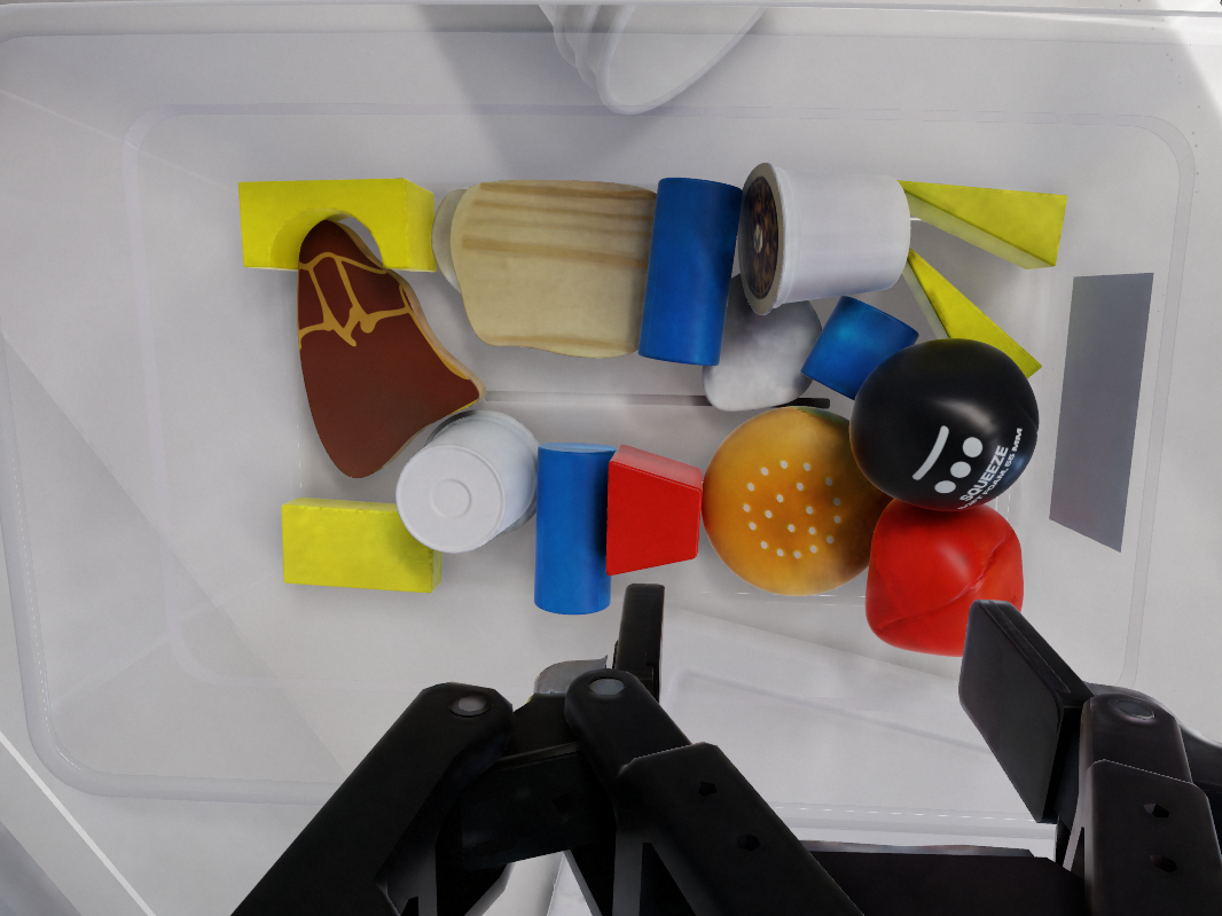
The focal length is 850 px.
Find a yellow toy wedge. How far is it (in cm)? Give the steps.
Position in the image: (997, 225)
Edges: (922, 220), (1061, 233)
Size in pixels = √((1061 - 922)² + (233 - 220)²) = 140 px
True size ≈ 4.7 cm
Depth = focal length × true size / size in pixels = 850 × 4.7 / 140 = 28.5 cm
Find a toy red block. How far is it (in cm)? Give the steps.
Position in the image: (665, 495)
Edges: (607, 509), (700, 511)
Size in pixels = √((700 - 607)² + (511 - 509)²) = 93 px
True size ≈ 3.2 cm
Depth = focal length × true size / size in pixels = 850 × 3.2 / 93 = 29.2 cm
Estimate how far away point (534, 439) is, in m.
0.33
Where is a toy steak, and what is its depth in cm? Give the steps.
Position in the image: (359, 330)
Edges: (298, 274), (417, 435)
Size in pixels = √((417 - 298)² + (435 - 274)²) = 200 px
True size ≈ 7.2 cm
Depth = focal length × true size / size in pixels = 850 × 7.2 / 200 = 30.6 cm
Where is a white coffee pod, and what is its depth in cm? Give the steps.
Position in the image: (800, 253)
Edges: (823, 171), (823, 297)
Size in pixels = 297 - 171 = 126 px
True size ≈ 4.0 cm
Depth = focal length × true size / size in pixels = 850 × 4.0 / 126 = 27.0 cm
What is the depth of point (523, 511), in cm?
32.1
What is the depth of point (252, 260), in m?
0.29
